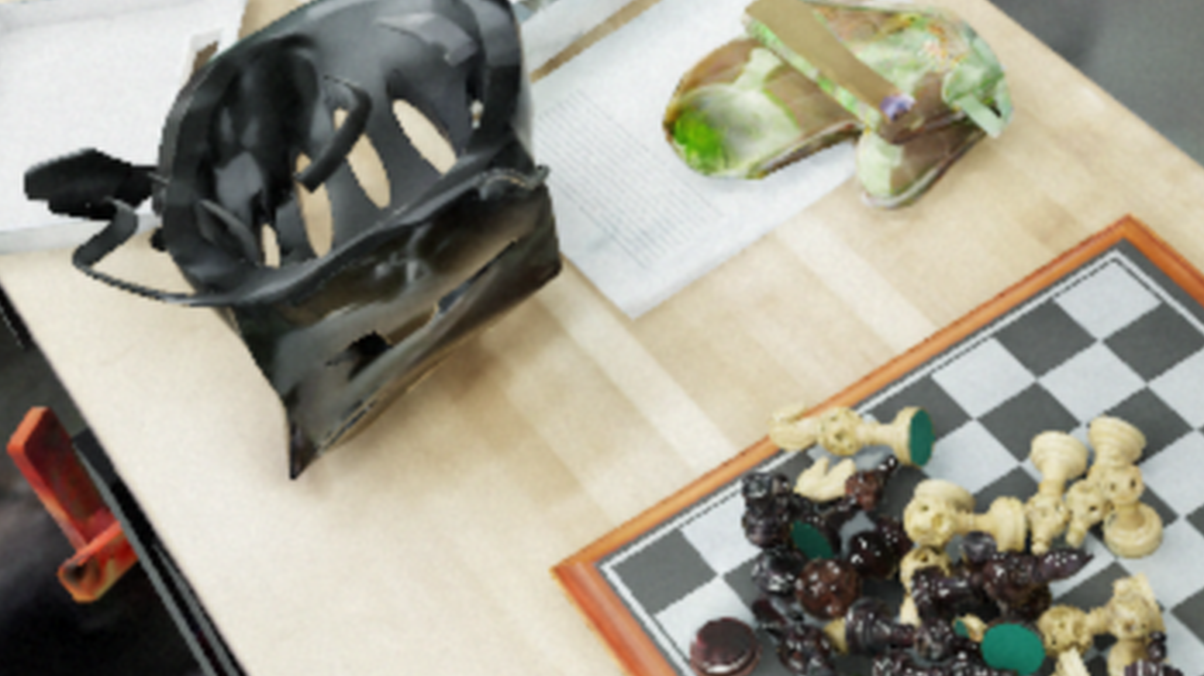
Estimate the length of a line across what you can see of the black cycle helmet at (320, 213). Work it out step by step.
Real span ≈ 23.0 cm
Edges: (185, 306), (527, 73)
Apparent span = sqrt((527 - 185)^2 + (306 - 73)^2) = 414 px
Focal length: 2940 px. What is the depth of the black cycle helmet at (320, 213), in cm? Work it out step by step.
Depth = focal length * real span / apparent span = 2940 * 23.0 / 414 = 163.3 cm
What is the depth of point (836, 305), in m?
1.649
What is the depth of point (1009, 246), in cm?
164.0
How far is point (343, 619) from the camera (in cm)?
159.6
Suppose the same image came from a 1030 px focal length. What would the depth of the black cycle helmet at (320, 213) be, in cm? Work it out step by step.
Depth = focal length * real span / apparent span = 1030 * 23.0 / 414 = 57.2 cm
